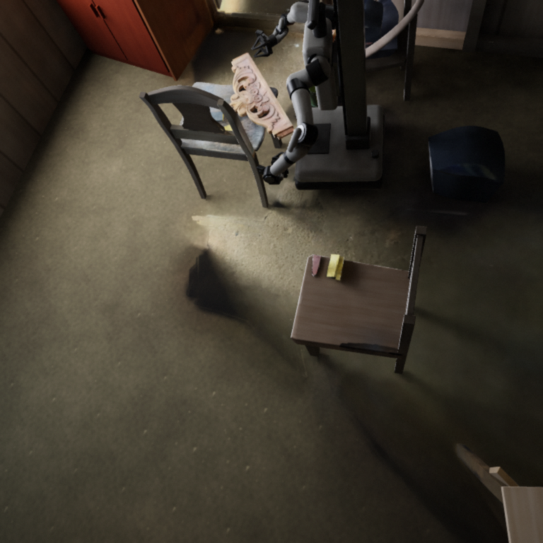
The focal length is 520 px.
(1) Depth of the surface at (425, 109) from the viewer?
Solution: 3.09 meters
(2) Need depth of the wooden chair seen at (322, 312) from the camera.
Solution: 2.29 meters
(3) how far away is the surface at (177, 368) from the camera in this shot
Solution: 2.80 meters
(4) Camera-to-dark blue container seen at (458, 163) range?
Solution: 2.57 meters
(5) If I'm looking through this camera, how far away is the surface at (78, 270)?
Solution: 3.14 meters
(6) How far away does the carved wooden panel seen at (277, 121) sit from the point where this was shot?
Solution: 2.65 meters
